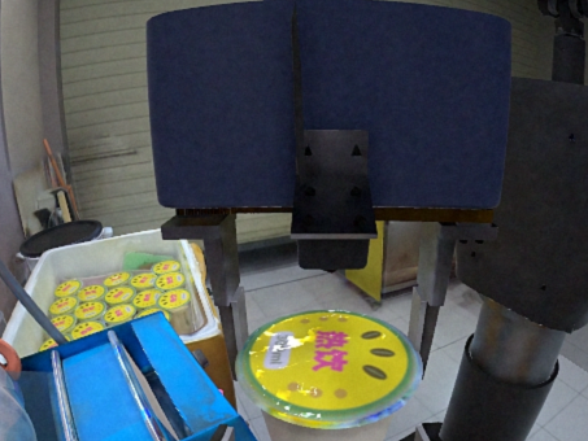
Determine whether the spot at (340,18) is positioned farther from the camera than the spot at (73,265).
no

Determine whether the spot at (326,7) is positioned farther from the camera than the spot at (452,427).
no

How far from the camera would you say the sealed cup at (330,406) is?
It's roughly 146 mm from the lens.

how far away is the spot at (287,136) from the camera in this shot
I'd estimate 144 mm.

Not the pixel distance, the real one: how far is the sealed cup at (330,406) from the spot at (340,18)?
155 mm or so.

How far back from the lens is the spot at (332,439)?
Somewhere near 149 mm.

